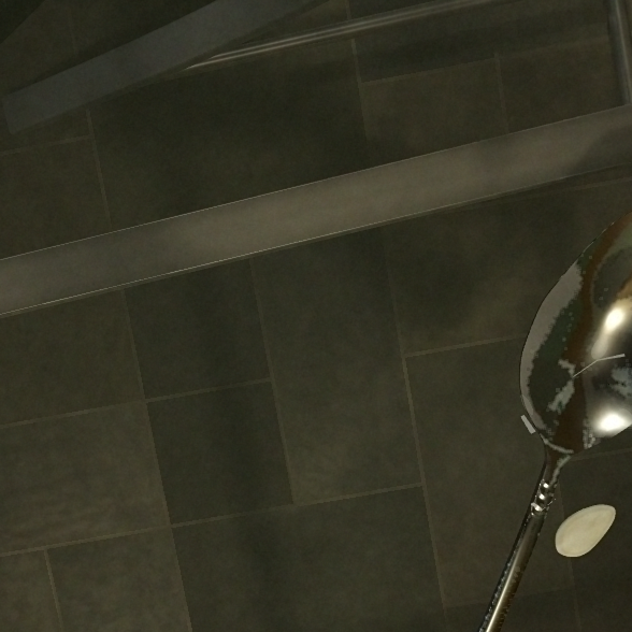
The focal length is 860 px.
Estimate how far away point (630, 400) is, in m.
0.247
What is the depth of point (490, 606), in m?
0.253
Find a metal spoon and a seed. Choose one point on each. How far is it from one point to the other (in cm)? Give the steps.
Metal spoon: pixel (571, 392), depth: about 25.1 cm
Seed: pixel (575, 528), depth: about 25.4 cm
Gap in the image plane: about 4.0 cm
Depth gap = 25.4 - 25.1 = 0.3 cm
Distance = sqrt(gap in the image plane^2 + depth gap^2) = sqrt(4.0^2 + 0.3^2) = 4.0 cm
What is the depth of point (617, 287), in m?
0.240
